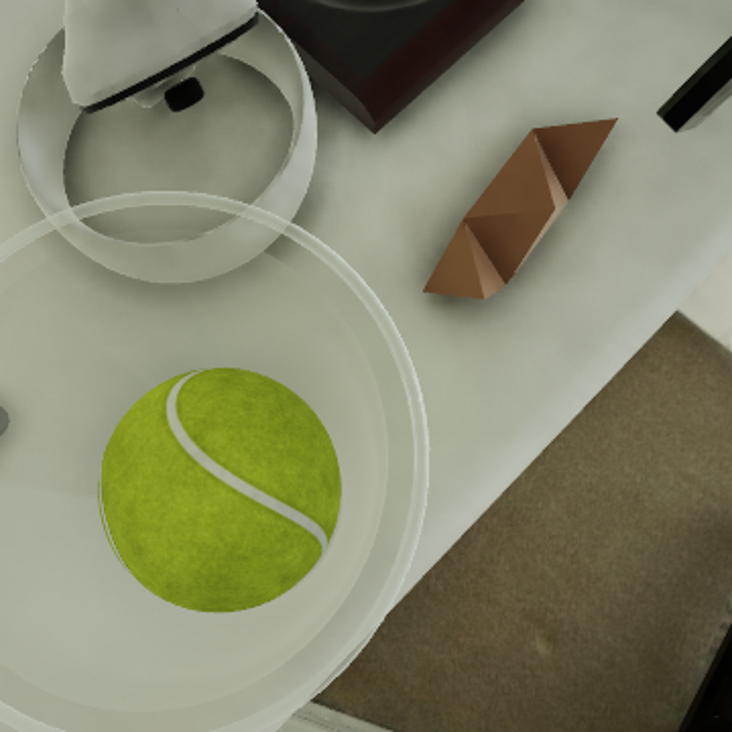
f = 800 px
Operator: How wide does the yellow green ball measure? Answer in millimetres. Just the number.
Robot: 58
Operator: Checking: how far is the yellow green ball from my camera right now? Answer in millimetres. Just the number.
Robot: 177
